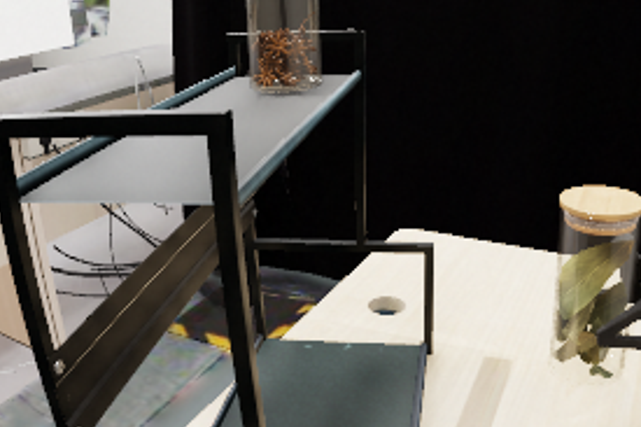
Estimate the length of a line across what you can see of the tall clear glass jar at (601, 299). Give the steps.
True size: about 6.2 cm
Endpoints: (554, 295), (631, 303)
Size in the image = sqrt((631 - 554)^2 + (303 - 295)^2) = 77 px
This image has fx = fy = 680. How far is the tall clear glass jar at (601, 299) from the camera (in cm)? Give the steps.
Distance = focal length * true size / size in the image = 680 * 6.2 / 77 = 54.8 cm
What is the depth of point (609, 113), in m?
1.666
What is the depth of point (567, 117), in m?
1.675
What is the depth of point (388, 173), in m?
1.895
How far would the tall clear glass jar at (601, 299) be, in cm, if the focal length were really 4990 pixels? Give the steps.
Distance = focal length * true size / size in the image = 4990 * 6.2 / 77 = 401.8 cm
